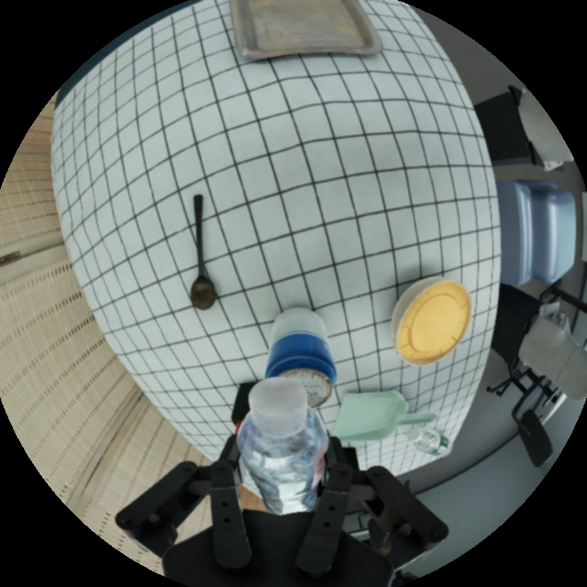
Input: How far is it from the bottle near (287, 456) over to the green dustpan near (371, 419)? In centimeters, please. Digits only.
Output: 33.7
Input: How far into the scene is the green dustpan near (371, 419), counting from the camera? In centimeters, please. Digits only.
Output: 34.2
Input: How far is pixel (182, 439) located from pixel (202, 204)? In centimeters, please. Digits only.
Output: 72.2
Input: Is pixel (202, 204) farther from the camera than the bottle near (287, 456)?
Output: Yes
Input: For this image, determine the depth of pixel (533, 262). In centimeters, please. Digits only.
Output: 26.4
